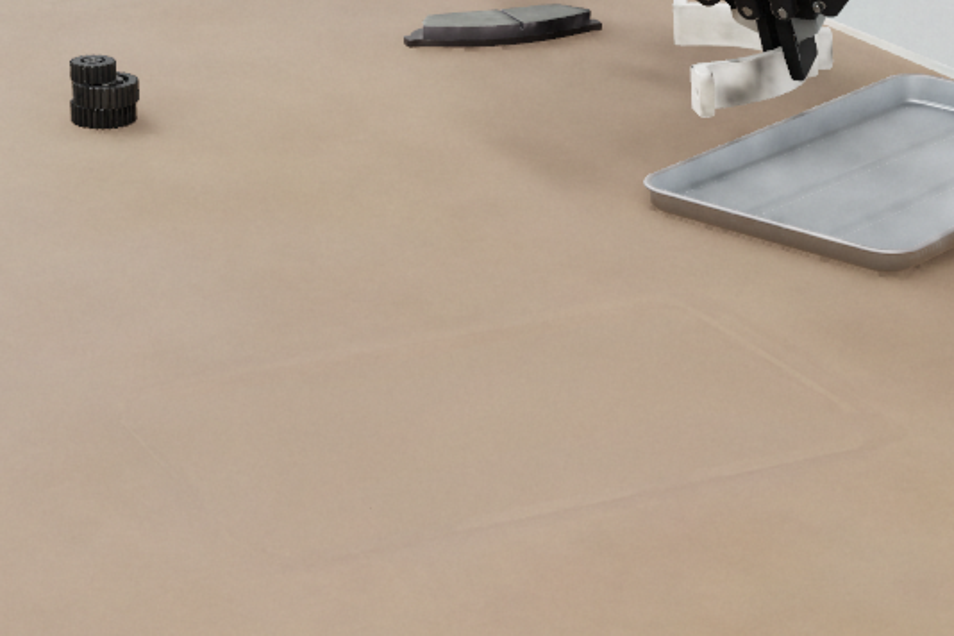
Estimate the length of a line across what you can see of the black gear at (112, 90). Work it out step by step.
Real size ~ 3.3 cm
Edges: (71, 90), (138, 90)
Size in the image = 138 - 71 = 67 px
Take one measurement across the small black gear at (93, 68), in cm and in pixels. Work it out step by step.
Real size ~ 2.2 cm
Edges: (70, 68), (116, 68)
Size in the image = 116 - 70 = 46 px
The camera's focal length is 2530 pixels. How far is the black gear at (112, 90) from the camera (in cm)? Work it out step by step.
Depth = focal length * real size / size in the image = 2530 * 3.3 / 67 = 124.6 cm
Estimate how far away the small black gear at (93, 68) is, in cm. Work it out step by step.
Depth = focal length * real size / size in the image = 2530 * 2.2 / 46 = 121.0 cm
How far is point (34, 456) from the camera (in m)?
0.882
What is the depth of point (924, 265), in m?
1.091
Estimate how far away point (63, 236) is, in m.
1.095
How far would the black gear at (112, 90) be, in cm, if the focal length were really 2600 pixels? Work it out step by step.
Depth = focal length * real size / size in the image = 2600 * 3.3 / 67 = 128.1 cm
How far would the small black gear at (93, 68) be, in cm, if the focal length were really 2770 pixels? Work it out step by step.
Depth = focal length * real size / size in the image = 2770 * 2.2 / 46 = 132.5 cm
